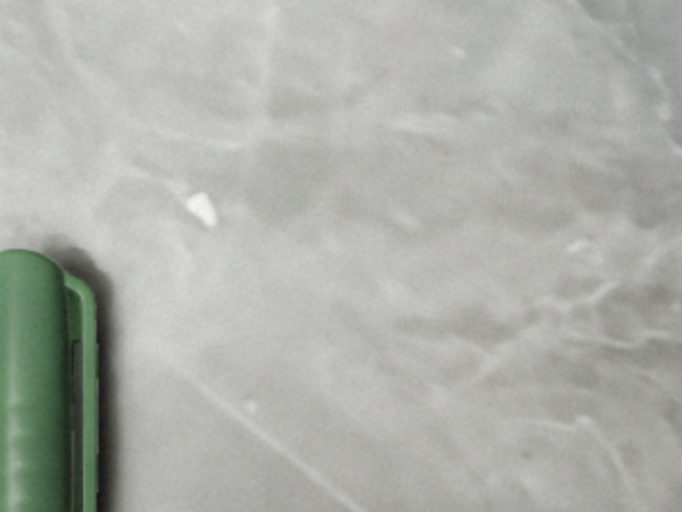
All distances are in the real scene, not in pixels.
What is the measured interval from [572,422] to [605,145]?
0.048m

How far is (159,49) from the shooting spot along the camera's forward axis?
0.587 feet

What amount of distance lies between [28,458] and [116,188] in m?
0.050

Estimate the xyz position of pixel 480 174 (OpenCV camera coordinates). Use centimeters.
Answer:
(2.3, -1.4, 18.0)

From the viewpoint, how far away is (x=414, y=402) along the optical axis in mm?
169

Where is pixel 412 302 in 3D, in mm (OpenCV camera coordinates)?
(11, 8, 173)

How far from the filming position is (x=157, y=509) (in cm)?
16.1

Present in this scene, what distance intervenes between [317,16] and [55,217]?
0.059 meters

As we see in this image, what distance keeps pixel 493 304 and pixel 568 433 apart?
0.024 m

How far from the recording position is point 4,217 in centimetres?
16.9

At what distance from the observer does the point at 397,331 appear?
0.563 feet

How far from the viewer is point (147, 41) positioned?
0.179 meters

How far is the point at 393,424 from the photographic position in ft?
0.551

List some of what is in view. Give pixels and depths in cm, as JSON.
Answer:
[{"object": "green pen cap", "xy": [62, 466], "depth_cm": 15.0}]

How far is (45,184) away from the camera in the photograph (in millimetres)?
171
